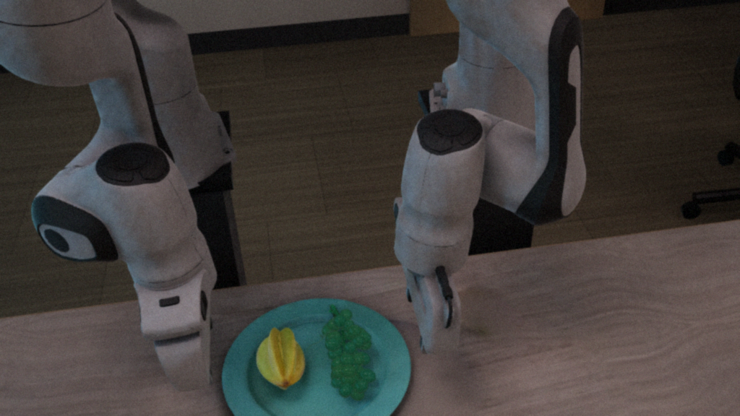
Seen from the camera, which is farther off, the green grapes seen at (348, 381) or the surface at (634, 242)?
the surface at (634, 242)

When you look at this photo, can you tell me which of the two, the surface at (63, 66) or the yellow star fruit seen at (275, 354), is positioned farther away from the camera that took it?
the yellow star fruit seen at (275, 354)

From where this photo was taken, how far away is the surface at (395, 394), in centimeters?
approximately 93.0 centimetres

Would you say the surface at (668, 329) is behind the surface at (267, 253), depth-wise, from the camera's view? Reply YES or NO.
NO

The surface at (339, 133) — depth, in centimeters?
approximately 283.0 centimetres

